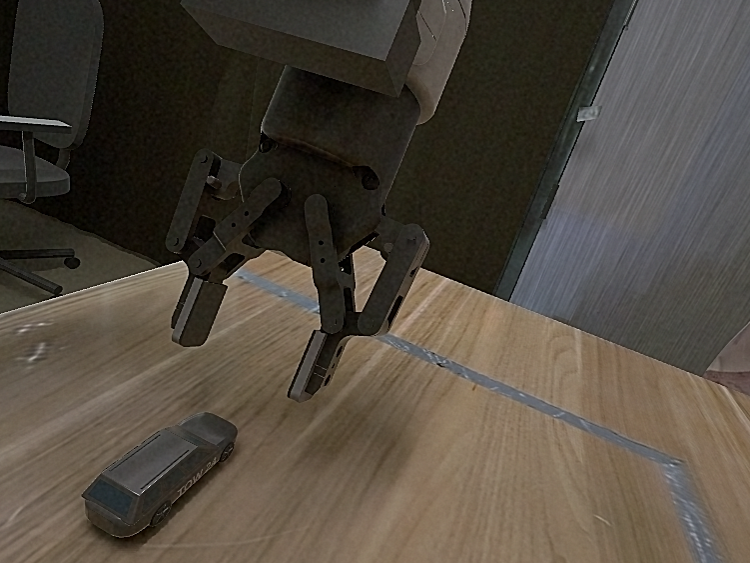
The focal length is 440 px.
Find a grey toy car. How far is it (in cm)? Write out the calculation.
Pixel: (160, 458)
Opposite edges: (136, 446), (181, 493)
Apparent span = √((181 - 136)² + (493 - 446)²) = 65 px
True span ≈ 2.9 cm
Distance from the camera = focal length × true span / apparent span = 440 × 2.9 / 65 = 19.6 cm
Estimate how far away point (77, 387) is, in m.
0.25
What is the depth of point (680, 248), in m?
1.54
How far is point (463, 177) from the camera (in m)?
1.64
